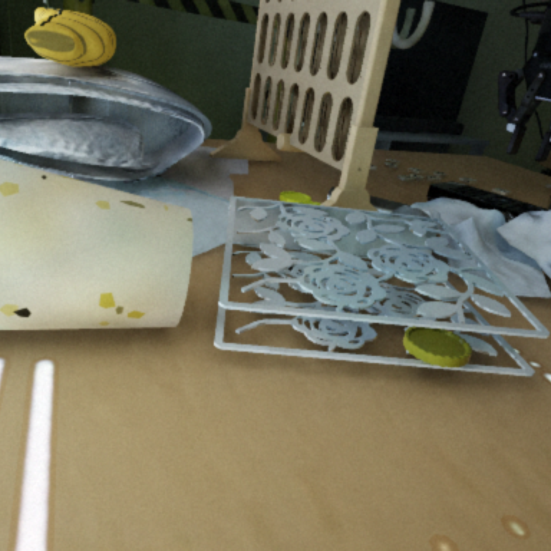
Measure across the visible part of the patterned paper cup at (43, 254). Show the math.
Physical span ≈ 6.9 cm
Endpoints: (43, 171), (43, 329)
Span in the image = 329 - 171 = 158 px
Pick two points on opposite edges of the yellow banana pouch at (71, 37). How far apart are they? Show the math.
Physical span ≈ 7.8 cm
Endpoints: (34, 24), (113, 53)
Span in the image = sqrt((113 - 34)^2 + (53 - 24)^2) = 84 px
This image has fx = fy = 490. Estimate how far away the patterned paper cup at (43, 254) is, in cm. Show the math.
Depth = focal length * physical span / span in the image = 490 * 6.9 / 158 = 21.4 cm
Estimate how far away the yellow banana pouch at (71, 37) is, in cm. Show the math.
Depth = focal length * physical span / span in the image = 490 * 7.8 / 84 = 45.5 cm
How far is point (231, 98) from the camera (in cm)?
231.0
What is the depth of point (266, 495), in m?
0.17
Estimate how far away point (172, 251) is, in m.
0.22
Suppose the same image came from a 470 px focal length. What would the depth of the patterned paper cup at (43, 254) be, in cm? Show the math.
Depth = focal length * physical span / span in the image = 470 * 6.9 / 158 = 20.5 cm
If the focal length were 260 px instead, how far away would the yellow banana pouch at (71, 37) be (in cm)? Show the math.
Depth = focal length * physical span / span in the image = 260 * 7.8 / 84 = 24.1 cm
